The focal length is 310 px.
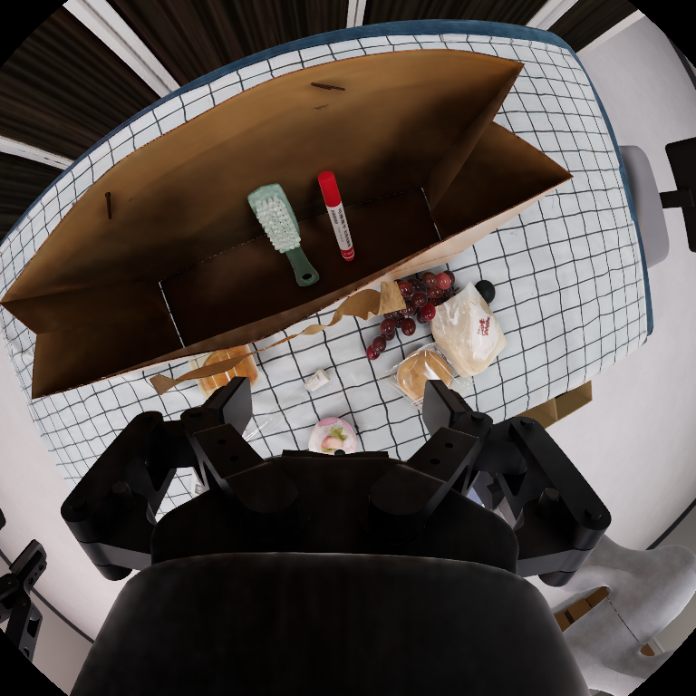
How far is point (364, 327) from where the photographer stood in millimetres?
414

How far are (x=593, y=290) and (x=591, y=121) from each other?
0.341 m

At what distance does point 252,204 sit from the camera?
0.816 ft

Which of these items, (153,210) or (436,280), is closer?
(153,210)

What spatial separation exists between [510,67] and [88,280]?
395 mm

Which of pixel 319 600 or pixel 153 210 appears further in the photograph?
pixel 153 210

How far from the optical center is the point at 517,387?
447 mm

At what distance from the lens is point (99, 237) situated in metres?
0.171

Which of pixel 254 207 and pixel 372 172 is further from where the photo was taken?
pixel 372 172

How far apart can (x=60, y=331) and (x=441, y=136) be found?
0.361m

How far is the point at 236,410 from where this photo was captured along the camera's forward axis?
0.123 m

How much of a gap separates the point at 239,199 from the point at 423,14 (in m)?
0.852

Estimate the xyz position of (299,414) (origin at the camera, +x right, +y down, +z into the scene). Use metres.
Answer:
(-0.071, 0.097, 0.438)

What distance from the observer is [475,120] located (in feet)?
0.647

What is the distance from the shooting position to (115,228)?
176 millimetres

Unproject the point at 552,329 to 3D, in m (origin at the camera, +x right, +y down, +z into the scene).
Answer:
(0.336, -0.031, 0.428)

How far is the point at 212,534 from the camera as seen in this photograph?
2.03 inches
